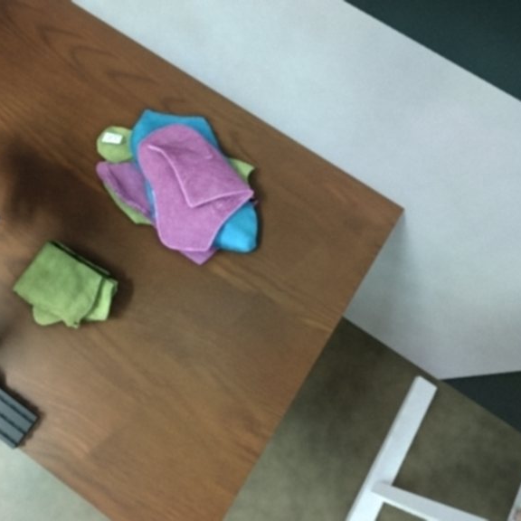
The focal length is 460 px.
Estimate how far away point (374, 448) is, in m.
1.522
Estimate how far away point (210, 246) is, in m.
0.901
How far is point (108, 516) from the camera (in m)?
0.750
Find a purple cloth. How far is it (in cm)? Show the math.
Position in the image: (190, 188)
Endpoints: (139, 142), (219, 228)
Apparent size = √((219 − 139)² + (228 − 142)²) = 117 px
Real size ≈ 22.5 cm
Distance from the camera = focal length × real size ÷ apparent size = 460 × 22.5 ÷ 117 = 88.5 cm
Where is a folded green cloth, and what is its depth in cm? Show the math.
Position in the image: (62, 291)
Endpoints: (26, 269), (106, 318)
Apparent size = √((106 − 26)² + (318 − 269)²) = 94 px
Real size ≈ 17.6 cm
Distance from the camera = focal length × real size ÷ apparent size = 460 × 17.6 ÷ 94 = 86.1 cm
